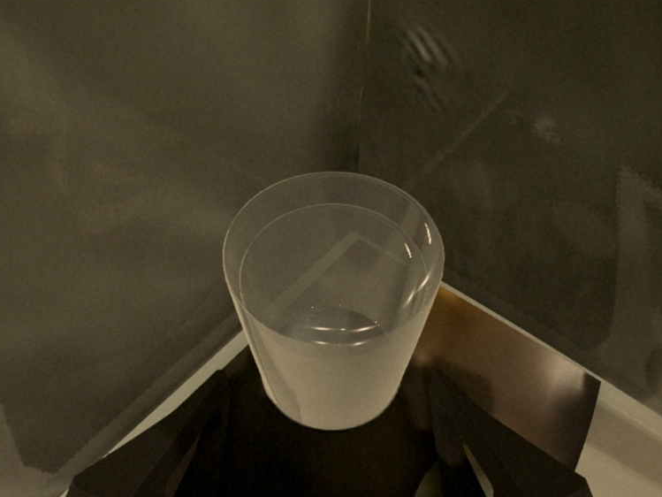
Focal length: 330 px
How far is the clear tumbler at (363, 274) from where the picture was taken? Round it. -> Maybe 8 centimetres.
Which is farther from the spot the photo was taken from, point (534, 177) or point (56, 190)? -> Point (534, 177) lies farther out.
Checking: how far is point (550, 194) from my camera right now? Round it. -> That's 13 centimetres.
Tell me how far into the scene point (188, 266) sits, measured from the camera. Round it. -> It's about 13 centimetres away.
